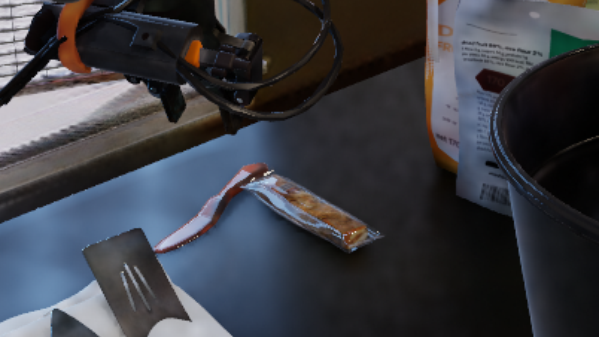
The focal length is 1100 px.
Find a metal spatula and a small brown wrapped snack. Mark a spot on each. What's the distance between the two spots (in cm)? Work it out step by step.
Metal spatula: pixel (134, 252), depth: about 85.5 cm
Small brown wrapped snack: pixel (331, 225), depth: about 94.8 cm
Gap across the image: about 16.6 cm
Depth gap = 94.8 - 85.5 = 9.3 cm
Total distance = sqrt(gap across the image^2 + depth gap^2) = sqrt(16.6^2 + 9.3^2) = 19.0 cm
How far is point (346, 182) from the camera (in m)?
1.053
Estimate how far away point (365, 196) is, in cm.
102.8
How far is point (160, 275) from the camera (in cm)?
84.7
